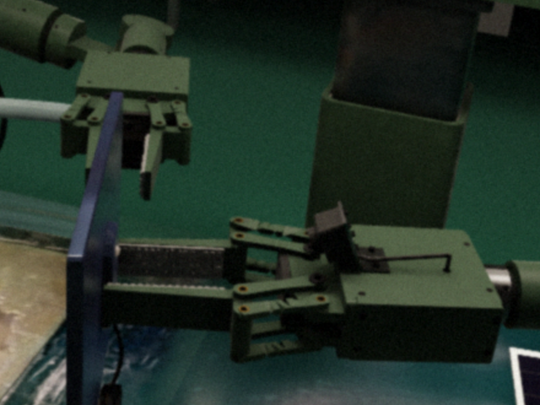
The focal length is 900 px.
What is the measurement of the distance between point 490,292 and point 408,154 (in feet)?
1.24

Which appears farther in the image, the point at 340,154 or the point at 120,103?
the point at 340,154

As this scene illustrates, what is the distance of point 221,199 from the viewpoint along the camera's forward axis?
255.8 centimetres

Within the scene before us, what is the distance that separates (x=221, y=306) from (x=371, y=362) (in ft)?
0.90

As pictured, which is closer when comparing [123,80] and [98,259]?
[98,259]

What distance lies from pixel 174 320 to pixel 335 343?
9.3cm

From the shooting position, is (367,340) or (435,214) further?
(435,214)

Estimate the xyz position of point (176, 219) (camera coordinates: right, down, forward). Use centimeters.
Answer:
(-25.1, 4.4, 243.2)

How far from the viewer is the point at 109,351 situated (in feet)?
2.41

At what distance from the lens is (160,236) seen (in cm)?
234.4

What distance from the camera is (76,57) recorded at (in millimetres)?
965

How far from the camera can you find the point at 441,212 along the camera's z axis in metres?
0.91

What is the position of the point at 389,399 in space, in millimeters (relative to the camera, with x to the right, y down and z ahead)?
(95, 156, 711)

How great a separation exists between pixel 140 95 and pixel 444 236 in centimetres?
30.4

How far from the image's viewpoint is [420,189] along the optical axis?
0.90m

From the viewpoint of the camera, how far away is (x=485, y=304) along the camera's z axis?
1.684ft

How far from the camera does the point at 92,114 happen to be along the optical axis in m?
0.71
